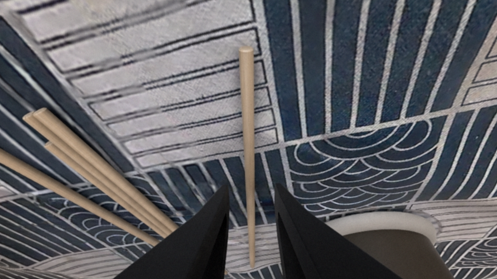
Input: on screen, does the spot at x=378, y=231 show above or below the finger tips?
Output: Below
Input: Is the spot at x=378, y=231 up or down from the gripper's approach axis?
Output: Down
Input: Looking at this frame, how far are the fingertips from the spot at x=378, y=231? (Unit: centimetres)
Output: 9.5 cm
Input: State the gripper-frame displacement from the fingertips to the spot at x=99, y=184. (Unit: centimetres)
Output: Left: 8.1 cm / up: 0.3 cm / forward: 0.6 cm
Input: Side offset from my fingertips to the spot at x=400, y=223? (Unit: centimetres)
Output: Right: 10.0 cm
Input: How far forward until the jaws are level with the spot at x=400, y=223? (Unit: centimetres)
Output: 1.0 cm
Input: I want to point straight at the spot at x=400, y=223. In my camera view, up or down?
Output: Down
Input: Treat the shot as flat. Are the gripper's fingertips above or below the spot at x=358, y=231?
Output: Above
